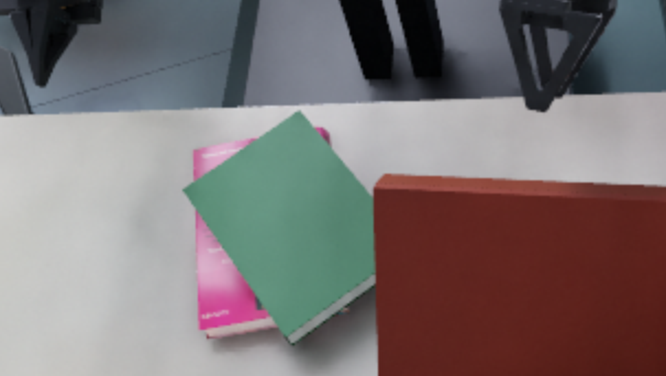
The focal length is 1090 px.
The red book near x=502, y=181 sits 2.6 ft from the camera.
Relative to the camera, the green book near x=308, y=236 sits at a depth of 4.0 ft.
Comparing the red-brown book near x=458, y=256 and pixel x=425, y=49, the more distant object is pixel x=425, y=49.
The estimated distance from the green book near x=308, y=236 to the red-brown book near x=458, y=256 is 1.4 ft.
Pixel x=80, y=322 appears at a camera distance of 4.2 ft.
